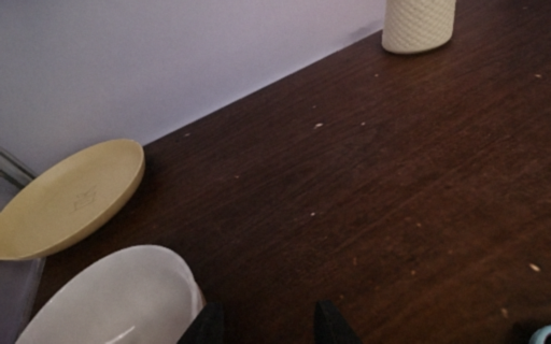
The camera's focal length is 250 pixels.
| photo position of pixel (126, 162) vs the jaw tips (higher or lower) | higher |
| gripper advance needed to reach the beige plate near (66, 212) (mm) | 231 |
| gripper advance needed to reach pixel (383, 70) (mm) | 355 |
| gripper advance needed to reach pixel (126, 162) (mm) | 301 |
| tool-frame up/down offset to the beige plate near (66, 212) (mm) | down by 101 |
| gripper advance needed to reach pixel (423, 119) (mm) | 222 |
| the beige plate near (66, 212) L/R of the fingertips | left |
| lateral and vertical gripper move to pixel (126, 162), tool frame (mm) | left by 217; down by 59 |
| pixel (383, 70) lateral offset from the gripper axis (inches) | right by 7.0 |
